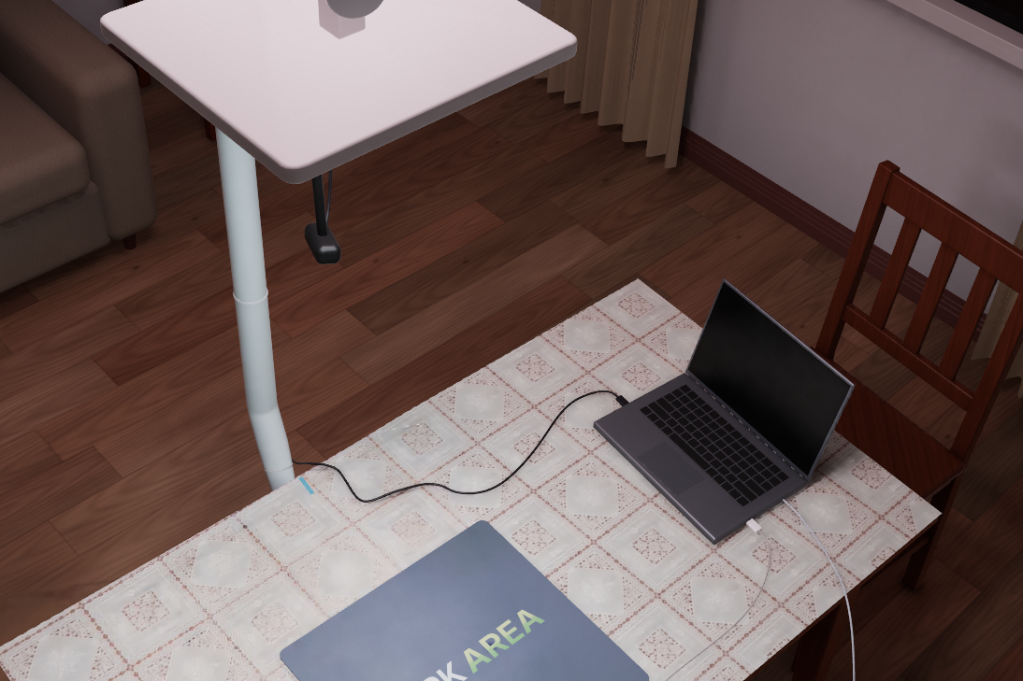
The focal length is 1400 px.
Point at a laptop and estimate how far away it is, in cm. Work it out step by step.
Position in the image: (795, 390)
Endpoints: (663, 495), (802, 341)
Span in pixels = √((802 − 663)² + (495 − 341)²) = 207 px
Real span ≈ 35.2 cm
Distance from the camera = focal length × real span / span in pixels = 1400 × 35.2 / 207 = 238.1 cm
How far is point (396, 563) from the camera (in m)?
2.230
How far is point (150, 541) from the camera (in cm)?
312.8
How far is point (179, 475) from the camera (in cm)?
327.5
